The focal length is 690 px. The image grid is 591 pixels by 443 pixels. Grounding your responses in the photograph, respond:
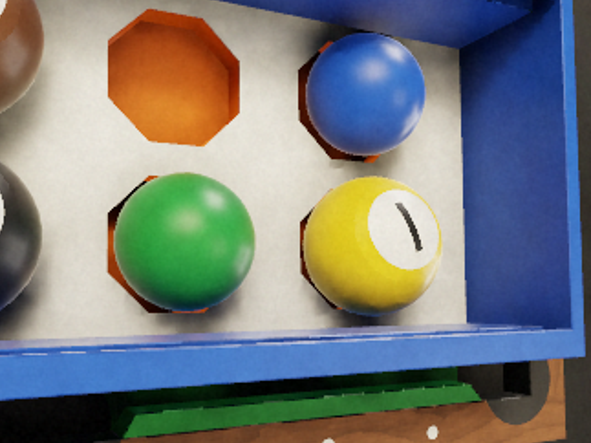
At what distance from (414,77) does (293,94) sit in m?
0.030

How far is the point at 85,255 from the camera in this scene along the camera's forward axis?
14.7cm

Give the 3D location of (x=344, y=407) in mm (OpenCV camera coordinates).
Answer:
(13, 47, 171)

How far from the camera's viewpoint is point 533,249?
6.58 inches

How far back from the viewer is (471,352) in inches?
5.56

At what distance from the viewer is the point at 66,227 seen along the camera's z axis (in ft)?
0.478

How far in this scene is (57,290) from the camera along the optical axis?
14.4 cm

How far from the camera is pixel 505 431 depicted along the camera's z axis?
0.191 meters

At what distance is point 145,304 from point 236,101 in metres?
0.053

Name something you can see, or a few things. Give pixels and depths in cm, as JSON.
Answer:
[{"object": "green ball", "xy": [158, 244], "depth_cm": 13.5}, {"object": "blue ball", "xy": [357, 118], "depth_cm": 16.1}]

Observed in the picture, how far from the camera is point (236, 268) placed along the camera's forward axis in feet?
0.464

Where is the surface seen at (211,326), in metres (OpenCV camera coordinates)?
(-0.019, 0.024, 0.157)

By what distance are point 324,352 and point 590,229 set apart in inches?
12.70

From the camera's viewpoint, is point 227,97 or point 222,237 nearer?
point 222,237

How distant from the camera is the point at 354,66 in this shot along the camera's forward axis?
0.524 ft

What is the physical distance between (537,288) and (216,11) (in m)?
0.102
